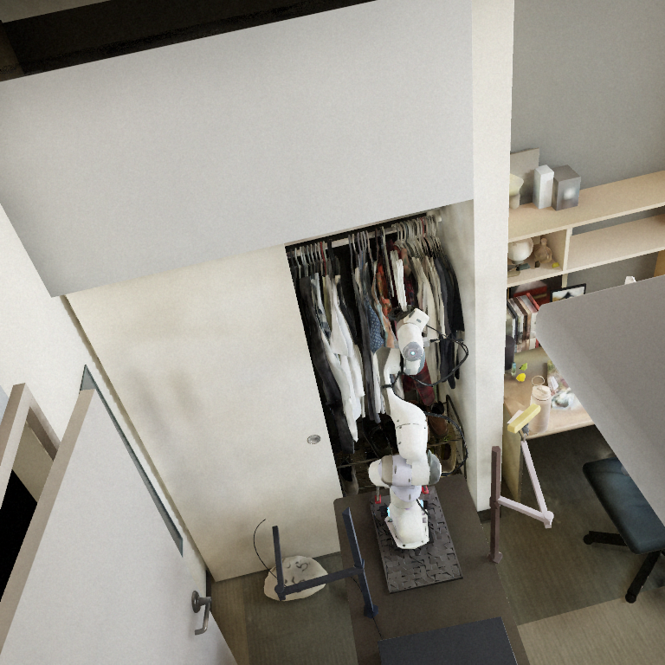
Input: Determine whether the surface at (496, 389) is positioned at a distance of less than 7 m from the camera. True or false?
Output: true
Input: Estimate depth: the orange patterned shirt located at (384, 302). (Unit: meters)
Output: about 2.90 m
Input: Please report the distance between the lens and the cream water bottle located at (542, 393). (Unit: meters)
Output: about 2.98 m
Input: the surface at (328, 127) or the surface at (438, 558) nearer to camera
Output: the surface at (328, 127)
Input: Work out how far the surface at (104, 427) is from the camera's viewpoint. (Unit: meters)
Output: about 1.91 m
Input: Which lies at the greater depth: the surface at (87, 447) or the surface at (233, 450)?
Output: the surface at (233, 450)
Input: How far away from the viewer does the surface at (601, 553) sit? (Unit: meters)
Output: about 3.42 m
